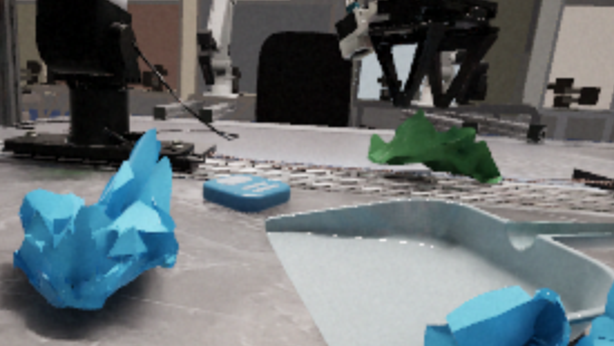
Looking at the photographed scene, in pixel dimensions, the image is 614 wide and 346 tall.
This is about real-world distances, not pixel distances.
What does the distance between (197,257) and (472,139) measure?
31.0 cm

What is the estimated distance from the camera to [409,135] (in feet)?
1.458

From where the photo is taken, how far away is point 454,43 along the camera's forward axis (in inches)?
17.48

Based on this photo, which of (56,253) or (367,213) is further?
(367,213)

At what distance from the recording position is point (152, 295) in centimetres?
15.5

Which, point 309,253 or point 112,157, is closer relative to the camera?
point 309,253

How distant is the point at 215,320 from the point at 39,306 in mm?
71

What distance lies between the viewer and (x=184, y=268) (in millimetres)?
182

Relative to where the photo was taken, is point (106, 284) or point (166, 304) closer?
point (106, 284)

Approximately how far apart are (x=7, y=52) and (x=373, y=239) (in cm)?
67.4

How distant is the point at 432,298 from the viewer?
0.189 m

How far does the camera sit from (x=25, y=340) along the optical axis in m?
0.115

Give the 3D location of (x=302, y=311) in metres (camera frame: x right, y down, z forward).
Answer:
(-0.004, 0.057, 0.164)

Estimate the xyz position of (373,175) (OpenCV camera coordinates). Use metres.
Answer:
(0.064, 0.003, 0.445)

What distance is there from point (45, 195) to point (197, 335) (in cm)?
9.7

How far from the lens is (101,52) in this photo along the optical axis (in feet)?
1.047

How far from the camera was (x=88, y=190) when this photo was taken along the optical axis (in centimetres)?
28.3
